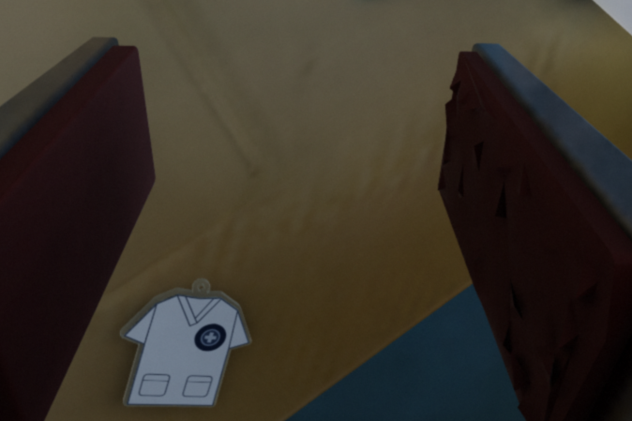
Question: how wide the white plastic tag is in cm? Return JSON.
Answer: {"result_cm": 4.6}

